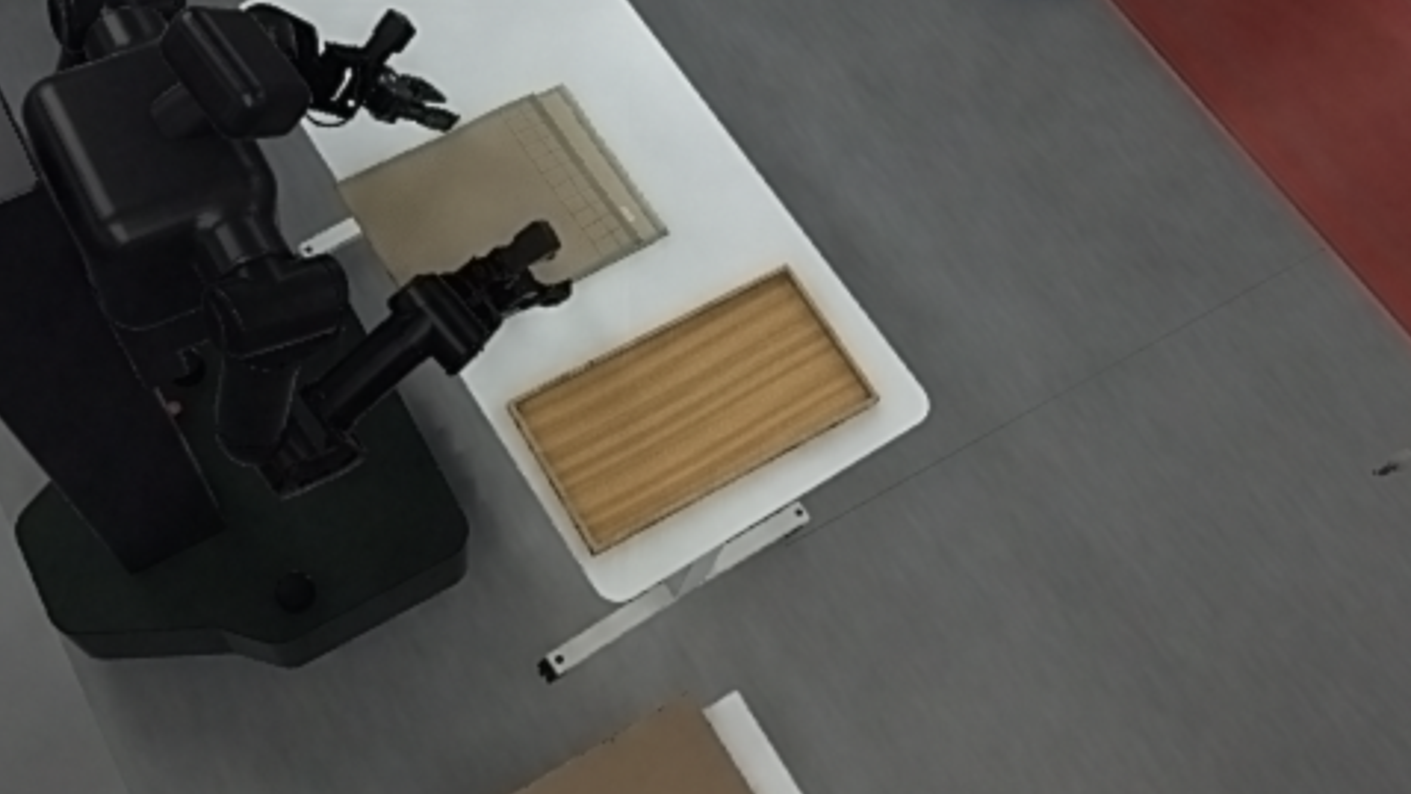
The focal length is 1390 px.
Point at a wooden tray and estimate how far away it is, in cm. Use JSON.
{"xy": [760, 388], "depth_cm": 210.9}
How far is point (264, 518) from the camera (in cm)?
242.0
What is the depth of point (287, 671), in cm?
262.9
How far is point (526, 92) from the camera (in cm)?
230.8
